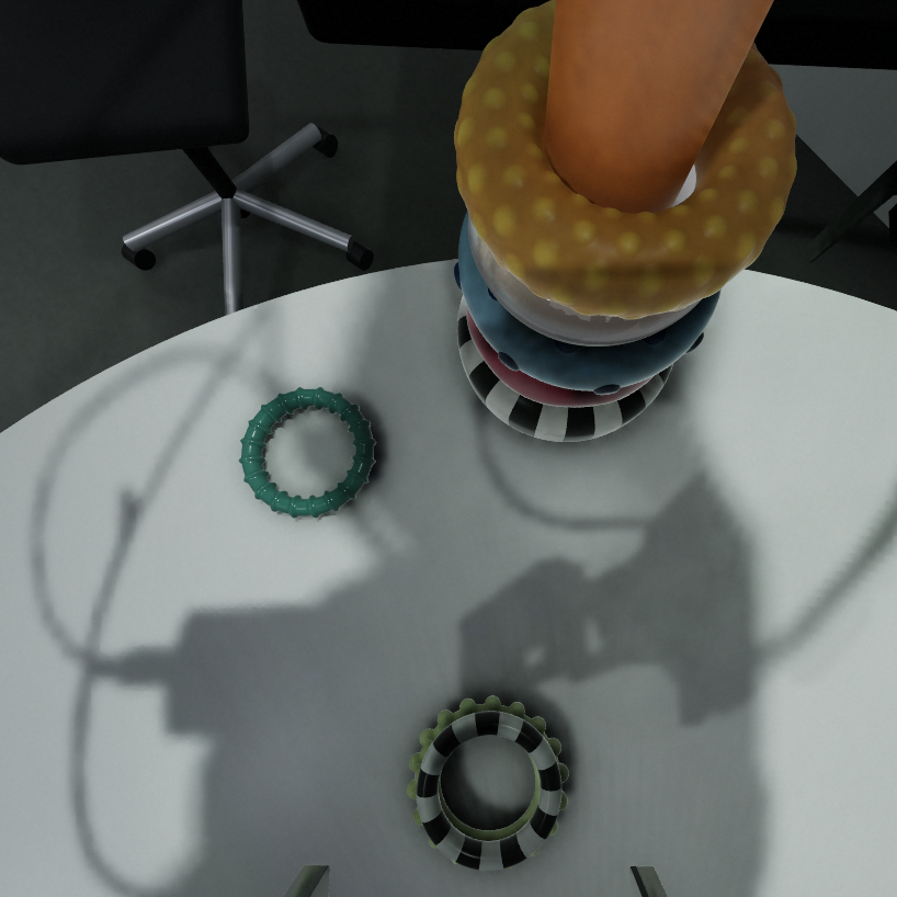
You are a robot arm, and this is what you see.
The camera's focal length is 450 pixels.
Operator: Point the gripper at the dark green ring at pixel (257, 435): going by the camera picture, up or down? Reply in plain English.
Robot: In the picture, up.
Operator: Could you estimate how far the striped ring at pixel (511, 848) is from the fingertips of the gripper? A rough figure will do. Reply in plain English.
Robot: Close to 5 cm.
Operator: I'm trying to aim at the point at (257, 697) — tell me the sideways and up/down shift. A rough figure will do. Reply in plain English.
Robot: 11 cm left and 4 cm up, roughly.
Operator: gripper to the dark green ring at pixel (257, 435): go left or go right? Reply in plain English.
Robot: left
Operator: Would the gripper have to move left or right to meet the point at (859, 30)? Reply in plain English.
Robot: Right, that's it.
